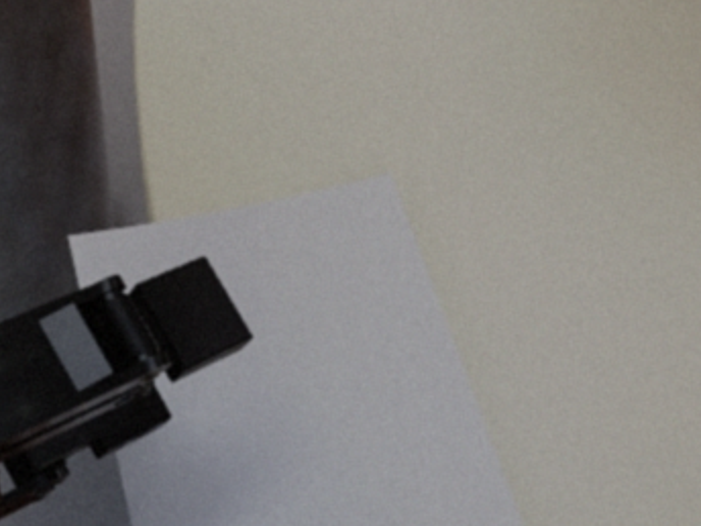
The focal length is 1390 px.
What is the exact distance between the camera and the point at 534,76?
1.340ft

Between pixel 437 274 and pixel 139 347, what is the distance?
0.490 feet

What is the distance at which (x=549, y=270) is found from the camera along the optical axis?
14.68 inches

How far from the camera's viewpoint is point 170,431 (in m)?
0.337

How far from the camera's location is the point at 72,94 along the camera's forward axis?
0.764 meters

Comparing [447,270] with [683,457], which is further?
[447,270]

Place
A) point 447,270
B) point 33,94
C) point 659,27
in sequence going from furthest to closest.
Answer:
point 33,94, point 659,27, point 447,270

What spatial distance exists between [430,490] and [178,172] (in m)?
0.113

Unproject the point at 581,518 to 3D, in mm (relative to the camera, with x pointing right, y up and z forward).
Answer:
(55, -61, 336)

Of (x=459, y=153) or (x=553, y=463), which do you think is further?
(x=459, y=153)

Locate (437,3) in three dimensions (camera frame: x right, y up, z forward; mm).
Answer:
(26, 79, 421)

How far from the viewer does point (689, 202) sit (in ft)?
1.275

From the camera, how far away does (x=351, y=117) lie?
0.395 m

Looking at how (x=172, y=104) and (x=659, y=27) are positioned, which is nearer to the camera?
(x=172, y=104)

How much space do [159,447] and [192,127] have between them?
9.9 cm

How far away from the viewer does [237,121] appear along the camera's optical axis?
391mm

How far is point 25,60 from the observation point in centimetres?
70.2

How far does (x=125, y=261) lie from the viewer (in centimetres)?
36.1

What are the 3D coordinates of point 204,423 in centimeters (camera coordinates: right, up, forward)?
(-3.6, -3.9, 33.9)

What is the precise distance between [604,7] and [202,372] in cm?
17.4

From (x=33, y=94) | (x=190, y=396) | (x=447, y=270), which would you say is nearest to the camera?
(x=190, y=396)

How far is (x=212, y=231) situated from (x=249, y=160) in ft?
0.086
